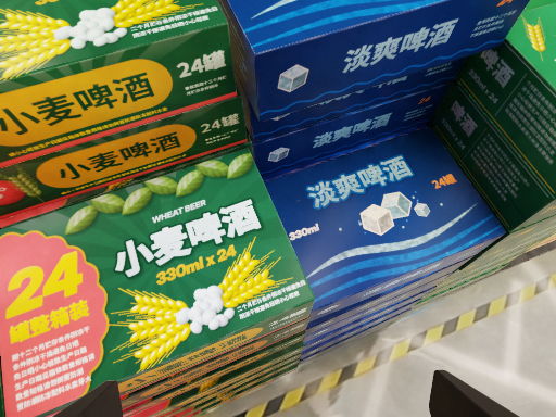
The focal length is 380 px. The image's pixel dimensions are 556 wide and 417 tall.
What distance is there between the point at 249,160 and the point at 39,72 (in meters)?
0.310

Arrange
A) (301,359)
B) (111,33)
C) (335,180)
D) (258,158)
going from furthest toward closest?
1. (301,359)
2. (335,180)
3. (258,158)
4. (111,33)

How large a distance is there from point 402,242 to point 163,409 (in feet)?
1.941

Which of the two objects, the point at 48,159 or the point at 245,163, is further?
the point at 245,163

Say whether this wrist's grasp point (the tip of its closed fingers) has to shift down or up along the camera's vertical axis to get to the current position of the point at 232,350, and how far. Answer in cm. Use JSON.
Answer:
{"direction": "down", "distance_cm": 17.5}

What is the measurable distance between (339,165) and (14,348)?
1.987 ft

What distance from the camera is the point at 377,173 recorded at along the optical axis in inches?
29.93

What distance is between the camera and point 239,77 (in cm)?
54.8

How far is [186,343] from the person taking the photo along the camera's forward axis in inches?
19.39

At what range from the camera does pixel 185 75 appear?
462 millimetres

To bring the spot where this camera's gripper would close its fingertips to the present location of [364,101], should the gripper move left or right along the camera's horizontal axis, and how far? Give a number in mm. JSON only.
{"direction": "right", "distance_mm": 152}

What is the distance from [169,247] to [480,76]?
0.586 meters

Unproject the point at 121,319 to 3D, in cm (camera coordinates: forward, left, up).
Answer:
(50.5, 21.0, -14.9)

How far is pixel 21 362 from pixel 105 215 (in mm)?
217

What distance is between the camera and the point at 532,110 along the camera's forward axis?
57.0cm

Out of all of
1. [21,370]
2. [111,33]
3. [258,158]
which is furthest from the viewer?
[258,158]

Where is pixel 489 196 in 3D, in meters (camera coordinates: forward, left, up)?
(0.717, -0.402, 0.024)

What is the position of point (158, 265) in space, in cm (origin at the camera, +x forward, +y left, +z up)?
(53.9, 17.2, -8.2)

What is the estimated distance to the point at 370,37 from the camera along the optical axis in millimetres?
462

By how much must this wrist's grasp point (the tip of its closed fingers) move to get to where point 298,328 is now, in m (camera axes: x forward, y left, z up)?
(0.577, -0.037, -0.165)

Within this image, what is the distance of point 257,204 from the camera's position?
58.3 cm

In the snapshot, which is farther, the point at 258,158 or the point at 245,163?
the point at 258,158

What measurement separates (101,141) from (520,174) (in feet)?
2.150

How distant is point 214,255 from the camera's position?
546 millimetres

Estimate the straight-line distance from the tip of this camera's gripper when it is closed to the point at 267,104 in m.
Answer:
0.434

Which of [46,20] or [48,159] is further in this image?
[48,159]

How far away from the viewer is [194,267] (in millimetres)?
538
